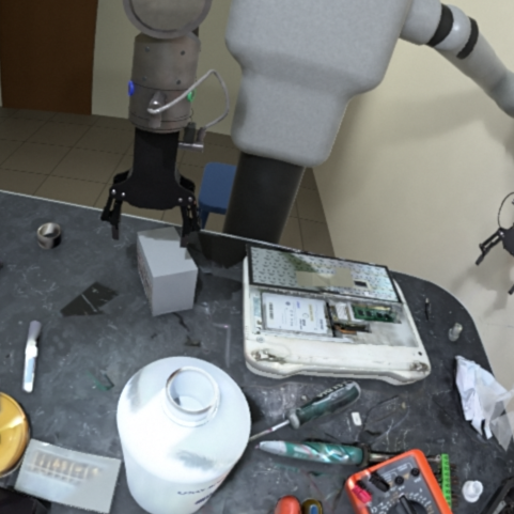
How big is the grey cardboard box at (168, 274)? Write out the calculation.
Real size ≈ 11.4 cm
Edges: (159, 228), (175, 310)
Size in pixels = √((175 - 159)² + (310 - 228)²) = 84 px
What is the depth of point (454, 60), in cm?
52.5
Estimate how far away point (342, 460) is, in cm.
36.8
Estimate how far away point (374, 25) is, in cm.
44.4
